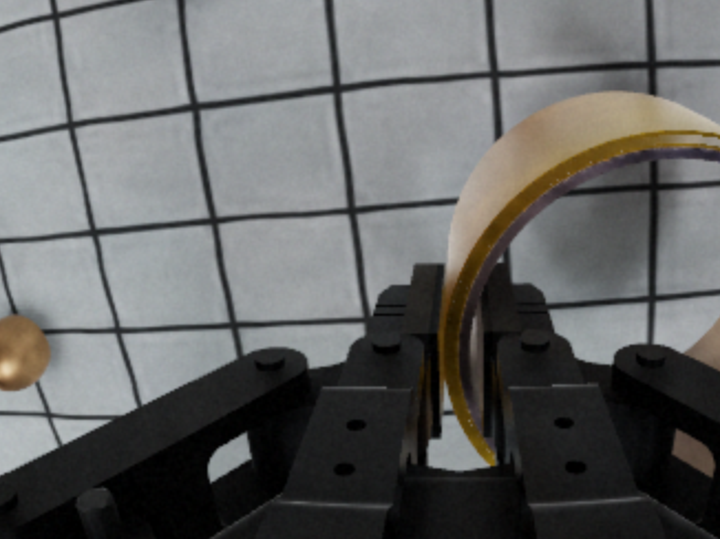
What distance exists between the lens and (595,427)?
0.081 m

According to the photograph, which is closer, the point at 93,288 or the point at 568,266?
the point at 568,266

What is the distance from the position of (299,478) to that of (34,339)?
21.7 centimetres

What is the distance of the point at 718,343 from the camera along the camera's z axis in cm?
17.7

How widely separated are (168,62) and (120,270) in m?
0.077

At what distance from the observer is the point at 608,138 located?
0.392 ft

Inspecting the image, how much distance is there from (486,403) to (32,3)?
202mm

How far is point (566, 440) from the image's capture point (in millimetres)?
79

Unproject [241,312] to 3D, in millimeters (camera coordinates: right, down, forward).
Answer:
(-41, 15, 247)

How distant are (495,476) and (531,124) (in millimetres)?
99

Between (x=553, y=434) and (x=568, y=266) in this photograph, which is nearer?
(x=553, y=434)

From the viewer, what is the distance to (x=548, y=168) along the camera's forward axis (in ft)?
0.398

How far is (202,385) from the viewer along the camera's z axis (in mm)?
107

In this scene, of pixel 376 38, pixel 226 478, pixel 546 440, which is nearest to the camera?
pixel 546 440

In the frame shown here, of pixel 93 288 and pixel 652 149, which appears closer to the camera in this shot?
pixel 652 149

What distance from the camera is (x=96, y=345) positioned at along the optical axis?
26.3 centimetres

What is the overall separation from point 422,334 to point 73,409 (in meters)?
0.209

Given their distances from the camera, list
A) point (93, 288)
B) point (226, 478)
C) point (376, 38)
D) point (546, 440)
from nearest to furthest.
point (546, 440) < point (226, 478) < point (376, 38) < point (93, 288)

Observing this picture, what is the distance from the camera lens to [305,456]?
8.0cm

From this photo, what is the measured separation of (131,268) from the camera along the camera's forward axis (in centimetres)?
24.8

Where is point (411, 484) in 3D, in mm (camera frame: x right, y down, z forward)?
(6, 26, 83)

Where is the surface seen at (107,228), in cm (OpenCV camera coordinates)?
(-9.1, -1.4, 24.4)

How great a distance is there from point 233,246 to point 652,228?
5.45 inches
